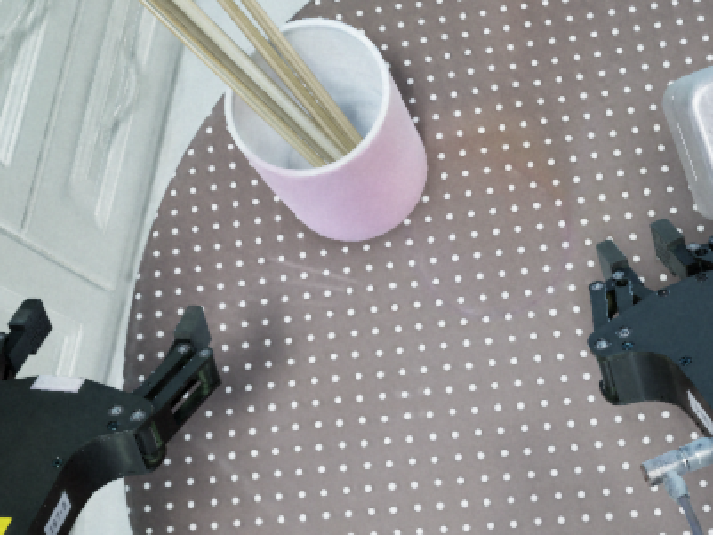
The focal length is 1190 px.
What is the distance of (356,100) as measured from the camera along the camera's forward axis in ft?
2.23

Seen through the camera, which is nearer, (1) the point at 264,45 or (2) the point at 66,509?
(2) the point at 66,509

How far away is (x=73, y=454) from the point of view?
457 millimetres

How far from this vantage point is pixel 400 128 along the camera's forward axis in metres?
0.60

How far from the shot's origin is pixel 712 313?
1.425ft

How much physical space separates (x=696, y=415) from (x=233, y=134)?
10.57 inches

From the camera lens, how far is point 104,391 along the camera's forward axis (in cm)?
48.1

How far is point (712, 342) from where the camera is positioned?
0.42 m

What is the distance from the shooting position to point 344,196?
1.964 ft

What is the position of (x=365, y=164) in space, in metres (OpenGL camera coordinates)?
(0.004, 0.050, -0.577)

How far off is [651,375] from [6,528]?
0.787 ft

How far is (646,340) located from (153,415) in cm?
19.3

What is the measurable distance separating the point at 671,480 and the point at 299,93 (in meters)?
0.30

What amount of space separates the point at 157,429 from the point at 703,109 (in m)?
0.26

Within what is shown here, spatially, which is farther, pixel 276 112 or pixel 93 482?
pixel 276 112

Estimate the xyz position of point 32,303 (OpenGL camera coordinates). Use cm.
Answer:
(-14.4, -1.6, -53.8)

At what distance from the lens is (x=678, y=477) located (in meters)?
0.39

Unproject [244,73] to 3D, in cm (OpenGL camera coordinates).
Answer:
(-5.4, 9.4, -58.1)

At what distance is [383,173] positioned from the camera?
0.60 m

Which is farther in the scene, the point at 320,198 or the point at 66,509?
the point at 320,198

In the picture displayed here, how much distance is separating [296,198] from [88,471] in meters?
0.19
